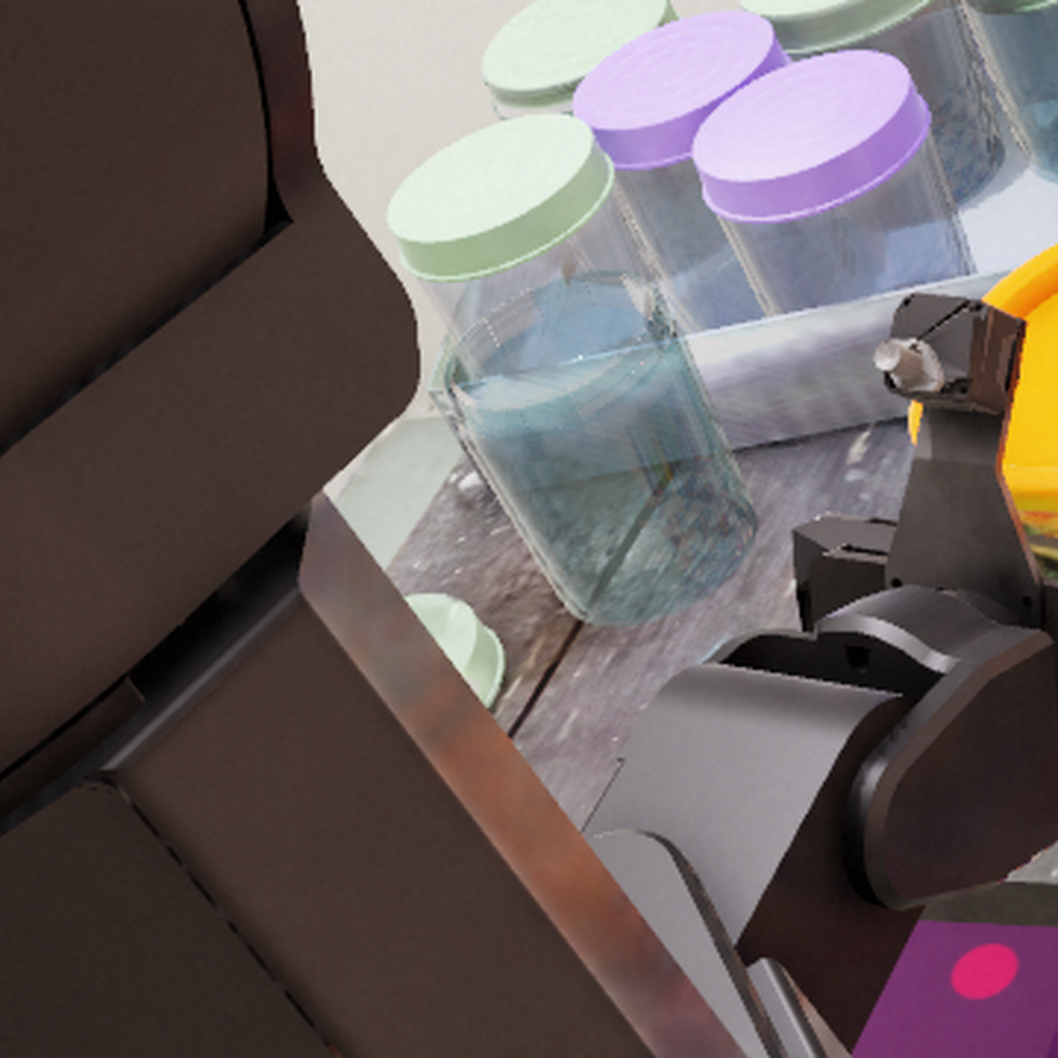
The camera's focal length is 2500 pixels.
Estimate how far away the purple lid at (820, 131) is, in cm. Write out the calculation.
Real size: about 9.3 cm
Opposite edges: (702, 190), (913, 85)
Apparent size = sqrt((913 - 702)^2 + (190 - 85)^2) = 236 px
Distance = focal length * real size / apparent size = 2500 * 9.3 / 236 = 98.5 cm
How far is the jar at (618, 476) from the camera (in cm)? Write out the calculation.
Real size: about 14.0 cm
Opposite edges: (526, 291), (684, 608)
Apparent size = sqrt((684 - 526)^2 + (608 - 291)^2) = 354 px
Distance = focal length * real size / apparent size = 2500 * 14.0 / 354 = 98.9 cm
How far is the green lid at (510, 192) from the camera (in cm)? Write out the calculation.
Real size: about 9.1 cm
Opposite edges: (400, 248), (599, 148)
Apparent size = sqrt((599 - 400)^2 + (248 - 148)^2) = 223 px
Distance = focal length * real size / apparent size = 2500 * 9.1 / 223 = 102.0 cm
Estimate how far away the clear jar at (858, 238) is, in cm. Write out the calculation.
Real size: about 9.0 cm
Opposite edges: (750, 284), (954, 199)
Apparent size = sqrt((954 - 750)^2 + (284 - 199)^2) = 221 px
Distance = focal length * real size / apparent size = 2500 * 9.0 / 221 = 101.8 cm
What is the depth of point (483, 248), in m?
1.004
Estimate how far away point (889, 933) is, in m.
0.578
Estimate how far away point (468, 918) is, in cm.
26.6
